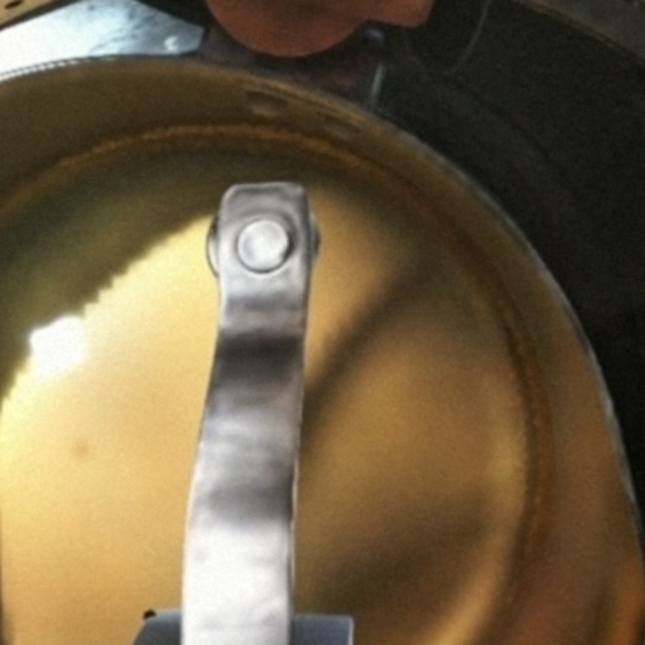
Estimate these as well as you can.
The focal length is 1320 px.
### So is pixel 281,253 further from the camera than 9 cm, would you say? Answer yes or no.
yes

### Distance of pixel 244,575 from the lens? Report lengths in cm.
It's roughly 14.5 cm from the lens.

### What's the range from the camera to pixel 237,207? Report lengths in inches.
Roughly 6.9 in from the viewpoint.

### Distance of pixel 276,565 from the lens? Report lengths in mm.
Around 145 mm.

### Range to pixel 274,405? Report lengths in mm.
Somewhere near 159 mm.

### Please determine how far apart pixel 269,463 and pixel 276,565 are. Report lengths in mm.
Around 12 mm.

